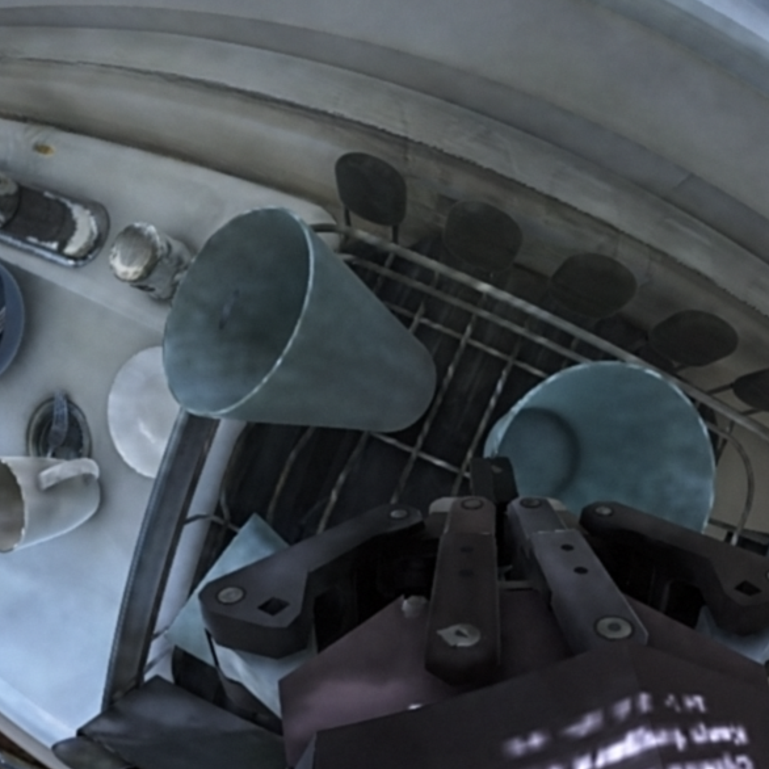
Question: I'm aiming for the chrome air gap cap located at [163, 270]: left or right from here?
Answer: Left, as far as I can tell.

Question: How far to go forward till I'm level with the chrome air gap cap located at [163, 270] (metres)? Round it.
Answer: 0.15m ahead.

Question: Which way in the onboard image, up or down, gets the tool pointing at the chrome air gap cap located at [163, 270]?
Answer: I'd say up.

